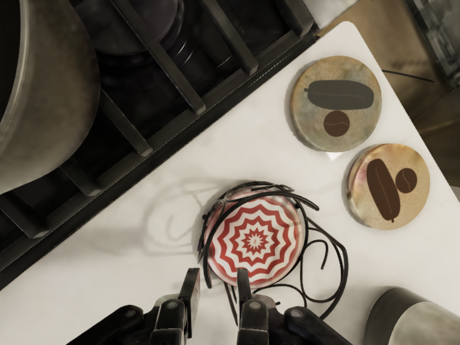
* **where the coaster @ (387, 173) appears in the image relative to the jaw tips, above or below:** above
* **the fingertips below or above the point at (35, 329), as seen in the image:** above
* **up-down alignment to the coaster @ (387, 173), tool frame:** up: 6 cm
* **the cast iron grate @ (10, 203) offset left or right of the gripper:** left: 17 cm
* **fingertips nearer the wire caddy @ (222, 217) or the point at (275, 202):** the wire caddy
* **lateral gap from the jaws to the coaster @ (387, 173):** right: 18 cm
